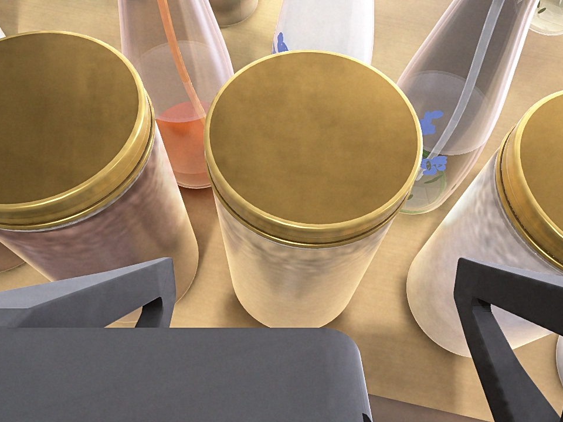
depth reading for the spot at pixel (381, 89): 20.3 cm
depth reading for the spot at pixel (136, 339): 7.0 cm
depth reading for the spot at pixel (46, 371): 6.7 cm
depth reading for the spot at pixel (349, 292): 27.8 cm
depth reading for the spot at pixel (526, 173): 18.6 cm
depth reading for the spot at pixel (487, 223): 21.3 cm
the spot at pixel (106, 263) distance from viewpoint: 23.2 cm
